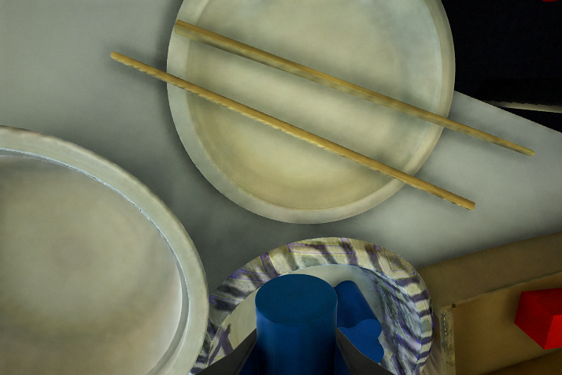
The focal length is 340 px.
Query: If I wanted my jaws lined up with the chopstick at [312, 139], how far would I slide sideways (centimetres)?
Result: About 0.6 cm to the right.
Query: To get the tool pointing straight at the wooden chopstick at [260, 57], which way do I go and by how much (centimetres)?
Result: Jog 1.9 cm to the left and 12.7 cm up.
Query: What's the camera's distance to the red block at [548, 314] (centimetres)?
Result: It's roughly 23.8 cm from the lens.
Query: I need to center on the red block at [548, 314]. Shift left or right?
Result: My answer: right.
Query: Robot, how far forward along the tool axis is the chopstick at [312, 139] from your fingertips (centimetres)?
Result: I'd say 3.0 cm.
Query: How far does the hand need to go straight ahead to be even with the wooden chopstick at [260, 57] (centimetres)?
Result: About 0.9 cm along the axis.
Query: Where does the chopstick at [312, 139] lie vertically with respect to the gripper's line of approach, according to the wrist camera (centimetres)?
Result: You need 9.3 cm up.
